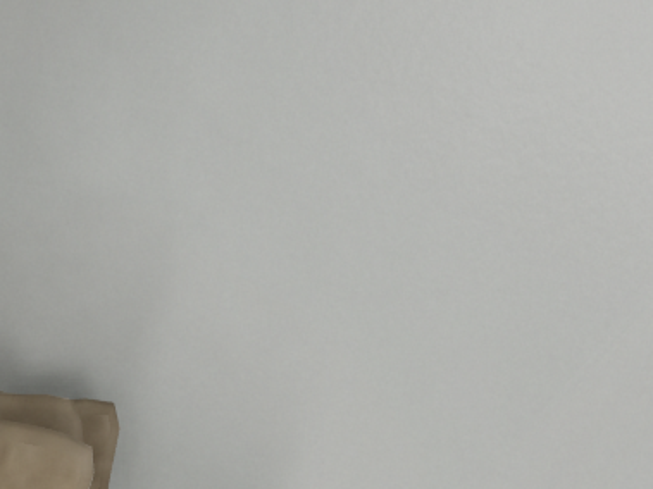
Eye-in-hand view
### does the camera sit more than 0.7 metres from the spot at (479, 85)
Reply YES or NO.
NO

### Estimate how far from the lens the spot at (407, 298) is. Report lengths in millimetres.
Estimated at 345 millimetres.

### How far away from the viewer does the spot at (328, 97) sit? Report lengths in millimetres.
I'd estimate 334 millimetres.

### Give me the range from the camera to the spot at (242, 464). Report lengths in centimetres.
Roughly 33.2 centimetres from the viewpoint.

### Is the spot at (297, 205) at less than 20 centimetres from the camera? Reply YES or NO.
NO

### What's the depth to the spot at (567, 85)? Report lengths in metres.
Depth: 0.358 metres.

